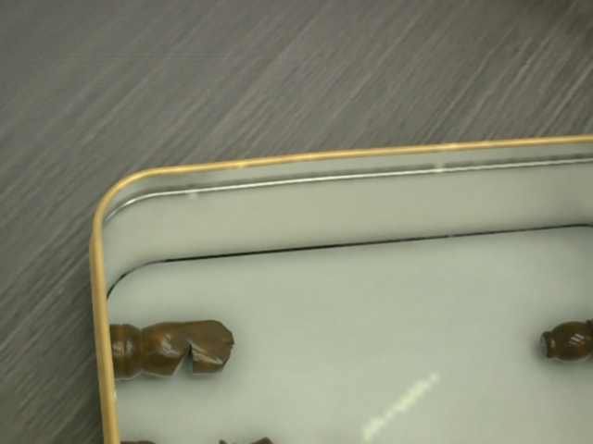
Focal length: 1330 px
> Determine whether the spot at pixel (x=573, y=240) is located at a distance greater than 90cm from the camera. Format: JSON
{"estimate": false}
> What's the distance from my viewpoint to the spot at pixel (x=435, y=203) (cm)? Format: JSON
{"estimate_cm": 42.8}
> For this image, determine the depth of the spot at pixel (x=37, y=208). Use cm. Format: JSON
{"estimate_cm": 44.7}
> Give me the range from the camera to the spot at pixel (x=536, y=274). Use cm. Format: JSON
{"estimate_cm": 44.0}
> The spot at pixel (x=324, y=166) — depth (cm)? Format: JSON
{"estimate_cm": 40.3}
